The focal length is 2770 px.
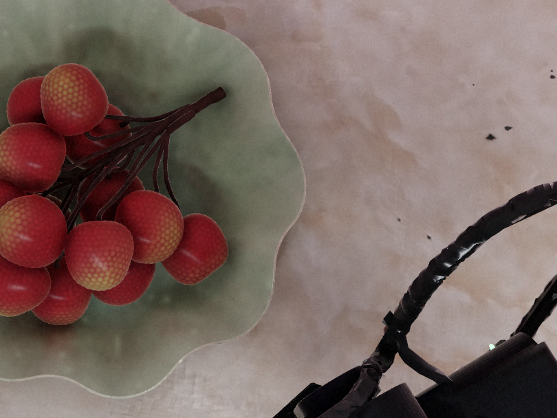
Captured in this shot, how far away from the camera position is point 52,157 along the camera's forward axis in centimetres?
149.6

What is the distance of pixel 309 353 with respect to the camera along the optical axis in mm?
1562

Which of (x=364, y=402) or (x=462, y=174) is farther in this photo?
(x=462, y=174)

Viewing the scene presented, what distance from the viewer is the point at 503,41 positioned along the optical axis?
1604mm

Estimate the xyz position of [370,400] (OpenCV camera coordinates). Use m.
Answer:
(0.039, 0.081, 1.166)

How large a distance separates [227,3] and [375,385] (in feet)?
1.541

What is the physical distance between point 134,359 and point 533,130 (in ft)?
0.891

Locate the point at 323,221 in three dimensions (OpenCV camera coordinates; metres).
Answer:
(0.026, 0.007, 1.576)

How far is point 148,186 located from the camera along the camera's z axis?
1.570 m

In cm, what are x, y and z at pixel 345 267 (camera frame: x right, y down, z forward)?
(3.8, 3.3, 157.2)

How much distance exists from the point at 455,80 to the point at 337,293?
0.469ft

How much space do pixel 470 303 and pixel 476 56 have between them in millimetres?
144

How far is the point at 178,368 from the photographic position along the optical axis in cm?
155.5

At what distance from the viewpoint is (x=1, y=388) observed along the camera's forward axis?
154.6 centimetres

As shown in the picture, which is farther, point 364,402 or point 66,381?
point 66,381

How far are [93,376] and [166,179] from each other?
0.381ft

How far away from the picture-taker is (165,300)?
5.077 feet

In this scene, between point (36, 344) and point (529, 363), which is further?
point (36, 344)

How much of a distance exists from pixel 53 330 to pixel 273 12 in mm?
228

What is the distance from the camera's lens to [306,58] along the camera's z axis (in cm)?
159.4

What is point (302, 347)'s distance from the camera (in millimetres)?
1562
